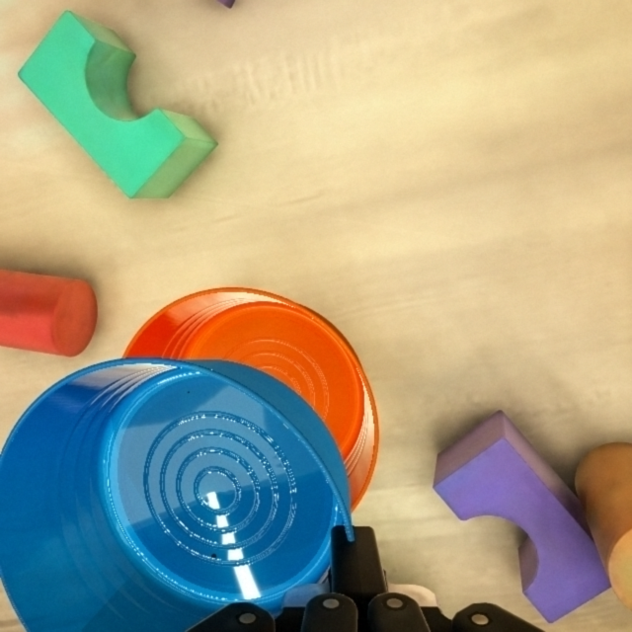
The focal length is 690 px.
Query: Is the purple notched block at (x=564, y=557) on the gripper's right or left side?
Result: Right.
Query: By how much should the gripper move forward to bring its tips level with the small green block at (x=107, y=124)?
Result: Around 11.8 centimeters.
Query: What lateral offset separates the red cylinder at (x=48, y=309) from the gripper's fingertips?
Result: Left 13.4 centimeters.
